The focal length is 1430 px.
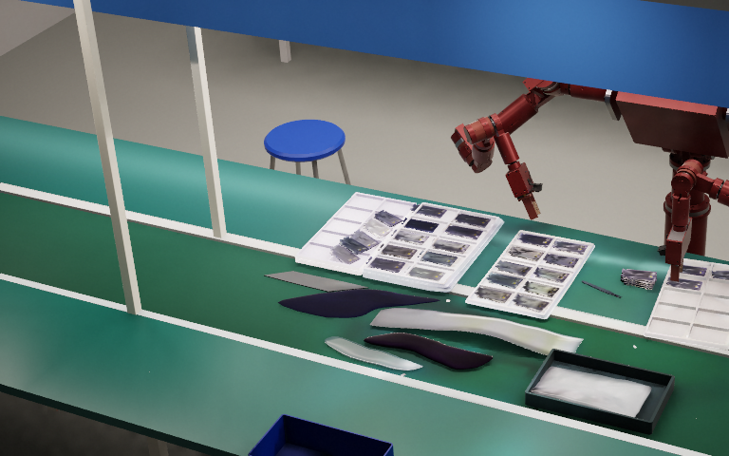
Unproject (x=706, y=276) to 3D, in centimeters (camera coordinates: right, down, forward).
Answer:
(95.9, 13.7, 401.4)

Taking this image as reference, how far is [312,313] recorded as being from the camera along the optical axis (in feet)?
13.133

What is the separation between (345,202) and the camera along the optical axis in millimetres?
4477

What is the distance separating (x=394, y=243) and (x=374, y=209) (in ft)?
0.716

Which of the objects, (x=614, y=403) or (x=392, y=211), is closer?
(x=614, y=403)

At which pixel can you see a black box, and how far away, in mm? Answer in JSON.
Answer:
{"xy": [626, 371], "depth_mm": 3655}

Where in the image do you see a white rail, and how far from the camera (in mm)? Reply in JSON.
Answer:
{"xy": [171, 224], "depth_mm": 4472}

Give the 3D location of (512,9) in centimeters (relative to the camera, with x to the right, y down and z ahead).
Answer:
(33.9, -50.0, 328.6)

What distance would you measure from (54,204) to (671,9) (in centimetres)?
231.2

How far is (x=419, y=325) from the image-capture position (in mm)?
3903

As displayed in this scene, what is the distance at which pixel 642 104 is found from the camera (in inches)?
158.40

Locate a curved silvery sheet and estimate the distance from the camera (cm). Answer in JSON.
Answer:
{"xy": [515, 332], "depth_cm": 382.7}

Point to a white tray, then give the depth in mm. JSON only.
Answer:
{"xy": [688, 318], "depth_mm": 3858}

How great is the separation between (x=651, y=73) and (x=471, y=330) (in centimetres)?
95.5

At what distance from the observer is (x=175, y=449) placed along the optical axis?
15.429ft

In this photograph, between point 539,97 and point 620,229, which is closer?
point 539,97

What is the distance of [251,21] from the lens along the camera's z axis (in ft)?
11.985

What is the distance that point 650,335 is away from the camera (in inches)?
149.45

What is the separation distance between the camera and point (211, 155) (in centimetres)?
423.7

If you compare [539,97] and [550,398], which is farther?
[539,97]

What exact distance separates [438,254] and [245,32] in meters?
0.924
